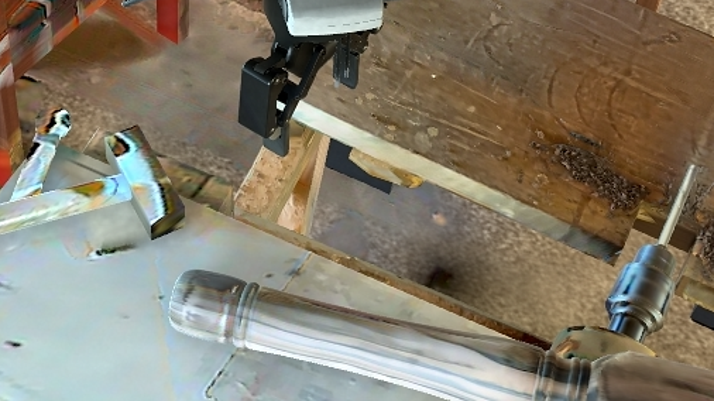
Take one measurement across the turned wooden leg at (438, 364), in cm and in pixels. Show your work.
True size: about 5.4 cm
Edges: (433, 395), (445, 329)
Size in the image = sqrt((445 - 433)^2 + (395 - 329)^2) = 67 px
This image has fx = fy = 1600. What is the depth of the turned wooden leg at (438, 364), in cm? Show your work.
Depth = focal length * true size / size in the image = 1600 * 5.4 / 67 = 129.0 cm
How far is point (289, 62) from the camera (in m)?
1.151
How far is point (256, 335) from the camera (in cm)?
131.0
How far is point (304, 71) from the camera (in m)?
1.172
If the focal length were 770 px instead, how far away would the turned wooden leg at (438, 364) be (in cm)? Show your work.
Depth = focal length * true size / size in the image = 770 * 5.4 / 67 = 62.1 cm
